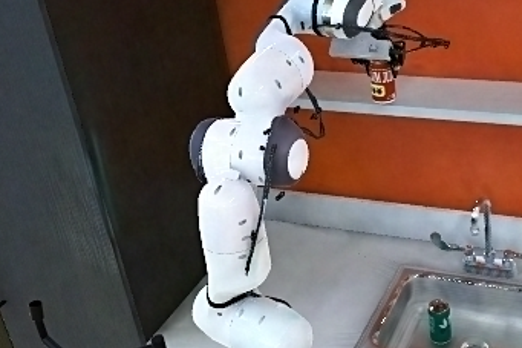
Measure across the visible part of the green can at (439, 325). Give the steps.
Real size ≈ 11.2 cm
Opposite edges: (437, 299), (441, 343)
Apparent size = √((441 − 437)² + (343 − 299)²) = 44 px
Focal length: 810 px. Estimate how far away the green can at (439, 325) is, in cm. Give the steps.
Distance = focal length × real size / apparent size = 810 × 11.2 / 44 = 206.2 cm
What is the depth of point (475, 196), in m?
2.199
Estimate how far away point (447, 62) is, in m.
2.045
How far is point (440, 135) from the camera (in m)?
2.153
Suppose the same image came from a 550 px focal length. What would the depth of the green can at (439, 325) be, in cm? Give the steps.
Distance = focal length × real size / apparent size = 550 × 11.2 / 44 = 140.0 cm
